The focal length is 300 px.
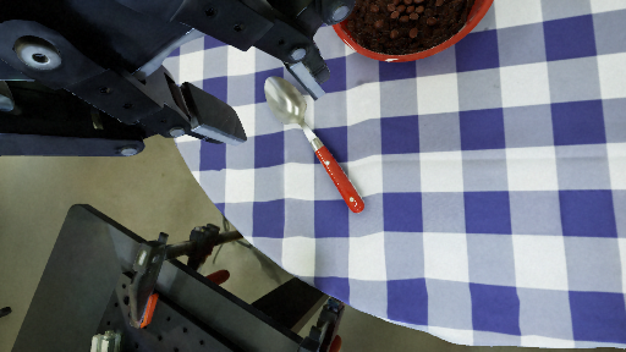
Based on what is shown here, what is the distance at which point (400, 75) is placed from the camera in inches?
13.41

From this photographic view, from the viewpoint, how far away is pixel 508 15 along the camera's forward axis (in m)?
0.314

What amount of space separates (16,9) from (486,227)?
0.344m

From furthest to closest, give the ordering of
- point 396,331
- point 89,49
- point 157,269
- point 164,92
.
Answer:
point 396,331 → point 157,269 → point 164,92 → point 89,49

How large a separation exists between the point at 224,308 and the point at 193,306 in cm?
4.1

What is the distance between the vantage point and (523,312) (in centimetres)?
28.3

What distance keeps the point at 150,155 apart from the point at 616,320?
153.8cm

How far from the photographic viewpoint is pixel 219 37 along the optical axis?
0.077 meters

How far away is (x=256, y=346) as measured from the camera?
1.069 ft

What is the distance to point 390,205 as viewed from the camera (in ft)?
1.080

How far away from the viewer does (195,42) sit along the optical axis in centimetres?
43.4

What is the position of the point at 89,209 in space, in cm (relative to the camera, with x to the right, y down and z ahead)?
(-31.1, 4.7, 41.9)

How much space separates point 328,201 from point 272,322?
14.8 centimetres

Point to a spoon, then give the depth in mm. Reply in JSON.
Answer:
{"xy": [281, 103], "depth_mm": 374}

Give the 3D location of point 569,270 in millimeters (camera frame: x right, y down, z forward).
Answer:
(236, 87, 276)

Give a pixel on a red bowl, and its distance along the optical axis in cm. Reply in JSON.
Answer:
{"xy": [345, 37], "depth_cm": 30.6}

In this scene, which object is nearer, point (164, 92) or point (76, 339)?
point (164, 92)

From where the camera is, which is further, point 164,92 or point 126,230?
point 126,230

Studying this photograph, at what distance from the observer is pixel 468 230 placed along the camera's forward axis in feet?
0.998
